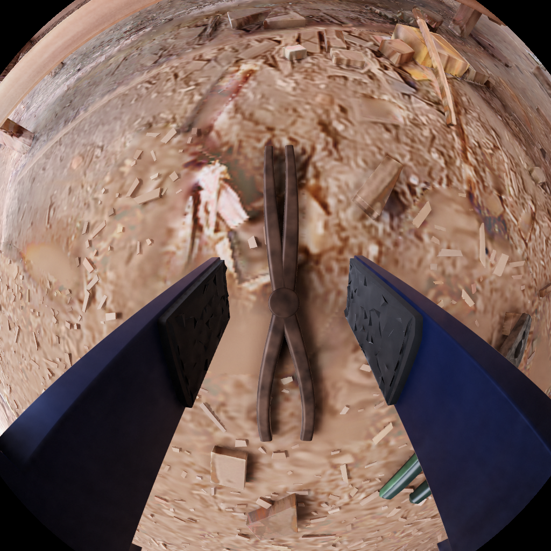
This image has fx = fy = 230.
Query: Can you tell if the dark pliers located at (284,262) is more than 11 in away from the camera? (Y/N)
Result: N
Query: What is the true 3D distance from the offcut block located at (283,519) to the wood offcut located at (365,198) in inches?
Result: Looks like 8.8 in.
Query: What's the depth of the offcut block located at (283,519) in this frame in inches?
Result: Roughly 4.1 in from the viewpoint.
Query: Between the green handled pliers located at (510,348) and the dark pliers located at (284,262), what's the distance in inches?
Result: approx 6.8 in
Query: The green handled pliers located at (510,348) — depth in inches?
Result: Estimated at 3.9 in.
